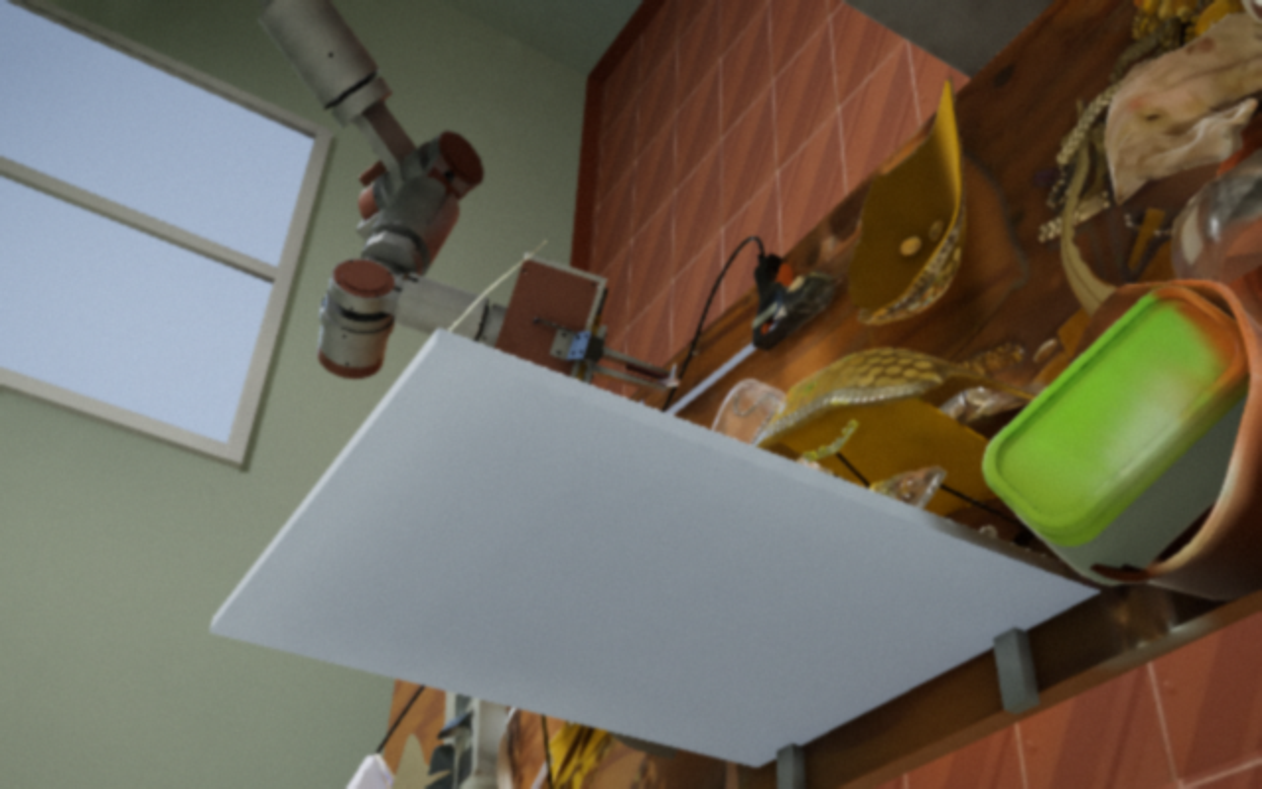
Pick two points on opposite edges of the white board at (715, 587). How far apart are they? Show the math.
Physical size ~ 44.0 cm
Edges: (320, 479), (1035, 675)
Apparent size = sqrt((1035 - 320)**2 + (675 - 479)**2) = 741 px
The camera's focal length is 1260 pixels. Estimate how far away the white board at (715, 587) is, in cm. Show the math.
Distance = focal length * physical size / apparent size = 1260 * 44.0 / 741 = 74.8 cm
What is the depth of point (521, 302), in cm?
120.4
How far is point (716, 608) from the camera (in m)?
0.762
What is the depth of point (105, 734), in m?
2.634
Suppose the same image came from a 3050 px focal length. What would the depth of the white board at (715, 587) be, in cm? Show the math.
Distance = focal length * physical size / apparent size = 3050 * 44.0 / 741 = 181.1 cm
